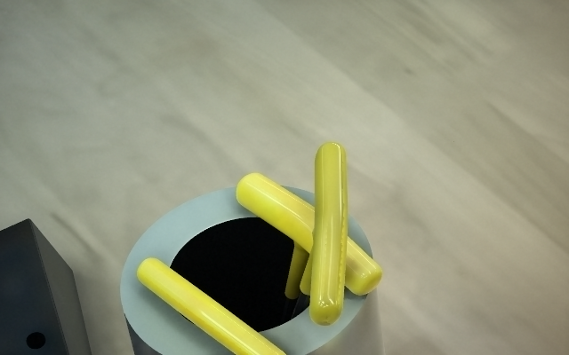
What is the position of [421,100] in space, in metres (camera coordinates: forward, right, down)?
(1.142, 0.073, -0.041)

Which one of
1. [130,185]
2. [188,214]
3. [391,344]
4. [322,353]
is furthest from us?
[130,185]

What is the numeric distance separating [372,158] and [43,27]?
22.7cm

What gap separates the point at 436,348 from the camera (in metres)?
1.017

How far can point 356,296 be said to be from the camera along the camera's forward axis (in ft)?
2.735

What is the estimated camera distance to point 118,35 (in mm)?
1211

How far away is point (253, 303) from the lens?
2.980 feet

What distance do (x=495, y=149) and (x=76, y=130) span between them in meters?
0.226

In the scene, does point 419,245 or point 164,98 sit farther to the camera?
point 164,98

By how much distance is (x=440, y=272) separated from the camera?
1.051 meters

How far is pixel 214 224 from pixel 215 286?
0.111 feet

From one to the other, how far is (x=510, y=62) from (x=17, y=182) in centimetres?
27.1

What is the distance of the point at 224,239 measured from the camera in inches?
34.60

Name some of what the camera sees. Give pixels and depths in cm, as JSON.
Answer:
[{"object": "yellow handled hex key", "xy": [242, 341], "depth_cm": 80.6}]

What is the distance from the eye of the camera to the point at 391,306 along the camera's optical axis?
1039 millimetres

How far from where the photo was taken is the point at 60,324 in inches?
39.64

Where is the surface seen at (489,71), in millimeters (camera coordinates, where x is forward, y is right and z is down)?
(1153, 110, -57)

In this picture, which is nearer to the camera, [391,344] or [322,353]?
[322,353]
